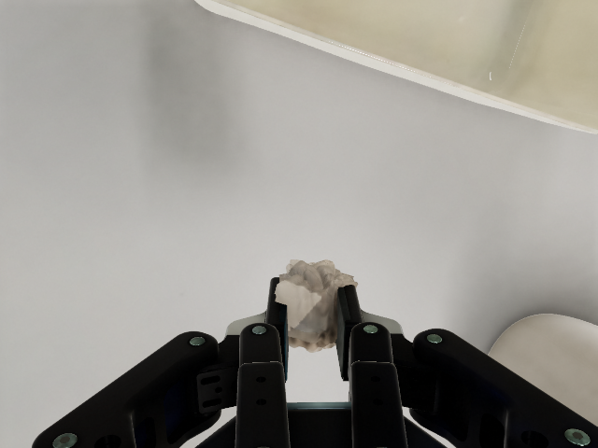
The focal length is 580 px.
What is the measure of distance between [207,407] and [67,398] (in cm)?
26.4

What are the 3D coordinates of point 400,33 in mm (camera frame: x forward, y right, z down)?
(367, 64, -121)

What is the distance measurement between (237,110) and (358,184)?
94mm

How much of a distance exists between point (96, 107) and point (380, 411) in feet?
0.918

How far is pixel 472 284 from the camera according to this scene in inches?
16.77

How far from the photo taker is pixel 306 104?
0.371 metres

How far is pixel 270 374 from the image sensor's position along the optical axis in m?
0.148

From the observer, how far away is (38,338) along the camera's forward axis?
1.241 feet

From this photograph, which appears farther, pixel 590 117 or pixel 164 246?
pixel 164 246

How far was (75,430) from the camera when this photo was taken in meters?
0.135

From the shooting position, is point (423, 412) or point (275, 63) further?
point (275, 63)

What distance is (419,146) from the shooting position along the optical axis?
392 millimetres

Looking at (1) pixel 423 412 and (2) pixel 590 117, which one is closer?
(1) pixel 423 412

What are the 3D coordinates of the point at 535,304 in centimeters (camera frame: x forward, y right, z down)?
(44.0, 18.0, 6.1)

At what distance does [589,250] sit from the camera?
0.437 m

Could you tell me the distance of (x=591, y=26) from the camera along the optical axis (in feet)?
1.070

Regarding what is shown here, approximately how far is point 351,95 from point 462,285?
161 mm
